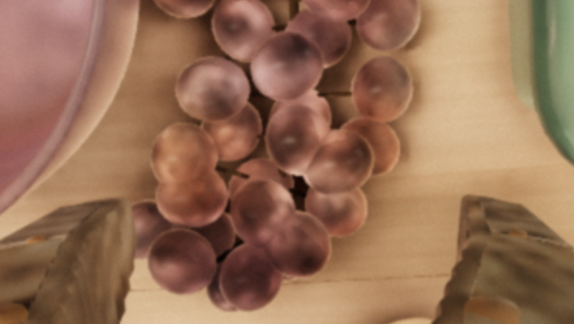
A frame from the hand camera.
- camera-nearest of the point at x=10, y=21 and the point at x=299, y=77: point at x=299, y=77
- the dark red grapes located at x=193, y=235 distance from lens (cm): 15.9
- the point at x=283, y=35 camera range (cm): 13.8
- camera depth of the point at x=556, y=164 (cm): 15.7
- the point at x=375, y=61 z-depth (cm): 14.9
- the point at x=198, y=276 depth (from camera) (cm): 15.5
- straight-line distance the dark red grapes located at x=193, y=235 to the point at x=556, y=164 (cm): 12.6
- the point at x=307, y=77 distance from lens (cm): 13.7
